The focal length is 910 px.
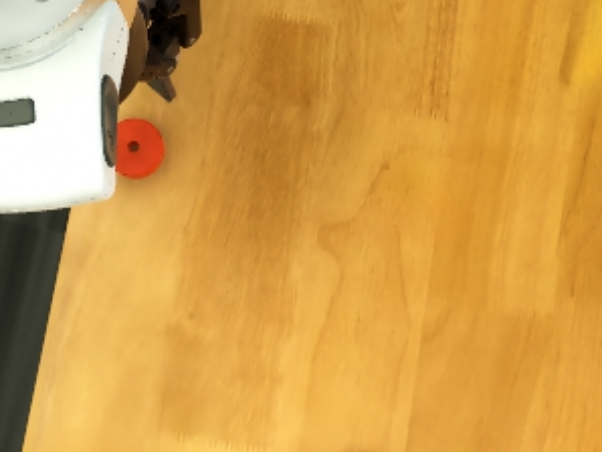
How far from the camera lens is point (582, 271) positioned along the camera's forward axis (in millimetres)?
548

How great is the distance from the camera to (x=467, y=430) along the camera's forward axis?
52.9cm

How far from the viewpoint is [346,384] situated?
53.5 centimetres

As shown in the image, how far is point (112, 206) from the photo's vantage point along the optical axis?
55.8 cm

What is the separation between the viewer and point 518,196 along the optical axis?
1.828 ft

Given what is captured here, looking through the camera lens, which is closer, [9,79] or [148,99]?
[9,79]

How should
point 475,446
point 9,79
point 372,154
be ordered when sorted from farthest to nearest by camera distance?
1. point 372,154
2. point 475,446
3. point 9,79

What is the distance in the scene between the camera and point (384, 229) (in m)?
0.554

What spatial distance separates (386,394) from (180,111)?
8.49 inches

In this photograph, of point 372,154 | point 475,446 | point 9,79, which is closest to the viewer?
point 9,79

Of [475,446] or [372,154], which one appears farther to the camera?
[372,154]

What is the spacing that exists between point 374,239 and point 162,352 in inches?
5.72

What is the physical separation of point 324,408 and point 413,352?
63 millimetres

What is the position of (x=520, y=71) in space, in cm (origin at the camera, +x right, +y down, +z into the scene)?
(13.6, -9.6, 57.3)

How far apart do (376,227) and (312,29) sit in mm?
133

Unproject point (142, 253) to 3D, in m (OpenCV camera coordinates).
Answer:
(-0.097, 0.017, 0.552)

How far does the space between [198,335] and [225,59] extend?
175 millimetres

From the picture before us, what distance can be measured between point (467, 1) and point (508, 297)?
0.190 meters

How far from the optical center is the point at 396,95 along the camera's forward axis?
22.46 inches

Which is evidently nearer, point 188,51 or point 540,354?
point 540,354

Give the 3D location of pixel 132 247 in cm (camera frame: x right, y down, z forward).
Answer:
(-10.3, 1.3, 55.3)

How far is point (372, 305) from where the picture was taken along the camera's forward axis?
0.545 meters

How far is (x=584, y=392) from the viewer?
1.750 feet
